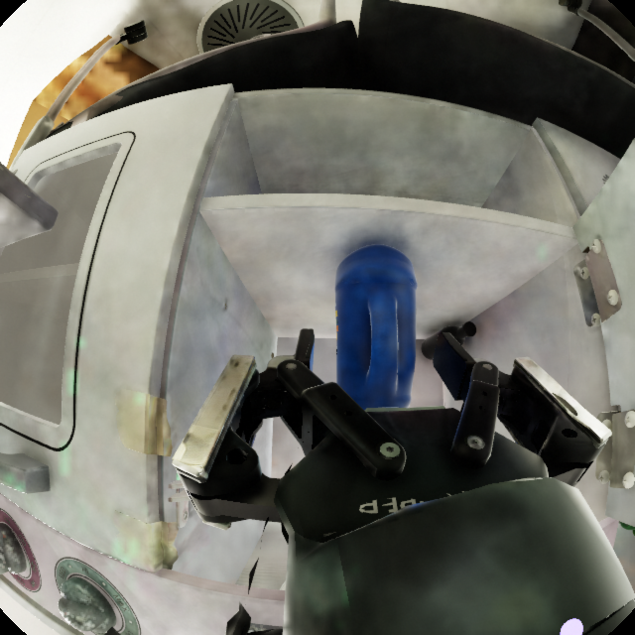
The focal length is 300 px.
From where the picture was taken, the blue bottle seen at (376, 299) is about 14.5 cm away.
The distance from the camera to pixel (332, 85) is 22.1 cm.
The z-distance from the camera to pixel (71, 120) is 22.2 cm.
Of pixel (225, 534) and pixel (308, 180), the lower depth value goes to pixel (225, 534).
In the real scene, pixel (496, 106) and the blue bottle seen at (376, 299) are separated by 24.5 cm, point to point.
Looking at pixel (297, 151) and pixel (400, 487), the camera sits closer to pixel (400, 487).
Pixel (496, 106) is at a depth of 19.6 cm.
